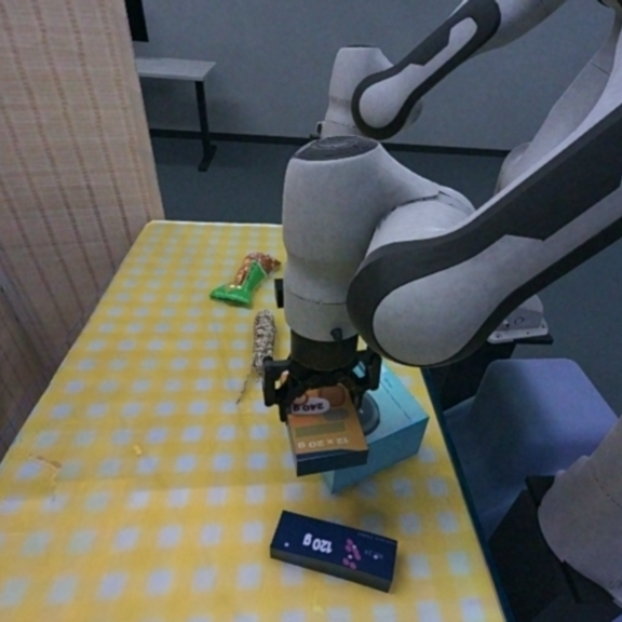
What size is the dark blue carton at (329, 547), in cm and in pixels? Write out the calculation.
True span ≈ 15.6 cm
Edges: (275, 531), (393, 567)
Apparent span = √((393 - 275)² + (567 - 531)²) = 123 px
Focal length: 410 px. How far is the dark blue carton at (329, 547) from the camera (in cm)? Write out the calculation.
Depth = focal length · true span / apparent span = 410 · 15.6 / 123 = 52.0 cm
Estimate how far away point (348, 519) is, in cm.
59.1
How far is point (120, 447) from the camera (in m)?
0.65
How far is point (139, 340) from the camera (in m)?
0.84
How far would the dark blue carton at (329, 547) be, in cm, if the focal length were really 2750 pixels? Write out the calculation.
Depth = focal length · true span / apparent span = 2750 · 15.6 / 123 = 348.8 cm
